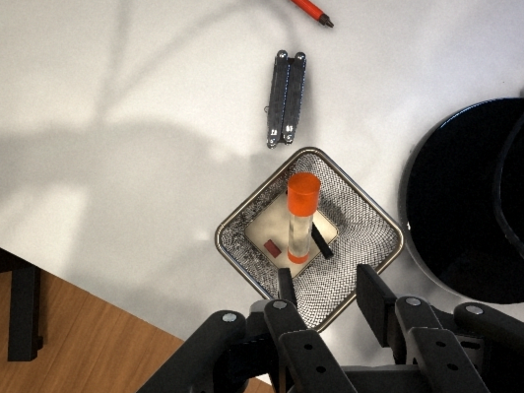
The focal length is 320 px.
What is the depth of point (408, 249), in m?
0.316
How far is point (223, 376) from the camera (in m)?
0.112
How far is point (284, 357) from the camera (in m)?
0.093
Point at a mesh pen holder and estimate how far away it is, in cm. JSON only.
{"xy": [252, 228], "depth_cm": 32.2}
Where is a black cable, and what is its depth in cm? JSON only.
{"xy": [509, 236], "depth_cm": 23.8}
